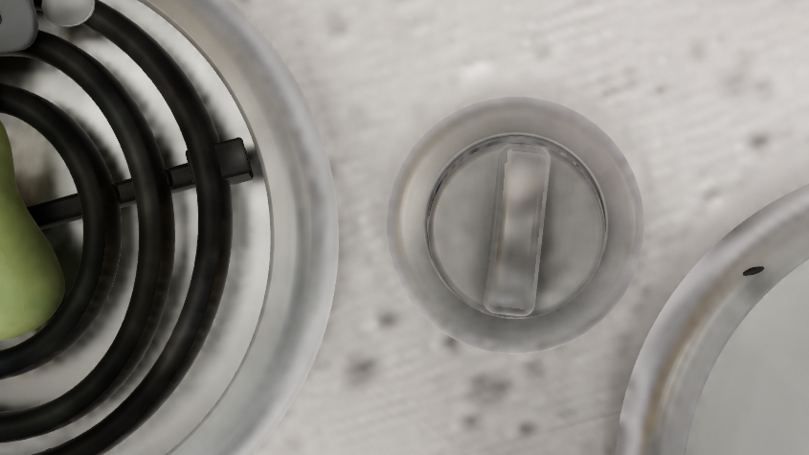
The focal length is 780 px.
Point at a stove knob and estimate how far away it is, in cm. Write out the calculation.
Pixel: (497, 207)
Edges: (453, 167), (579, 293)
Span in pixels = √((579 - 453)² + (293 - 167)²) = 178 px
Real span ≈ 3.5 cm
Depth = focal length · real span / span in pixels = 780 · 3.5 / 178 = 15.3 cm
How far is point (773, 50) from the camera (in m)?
0.165
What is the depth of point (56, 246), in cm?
16.2
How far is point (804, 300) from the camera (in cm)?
15.9
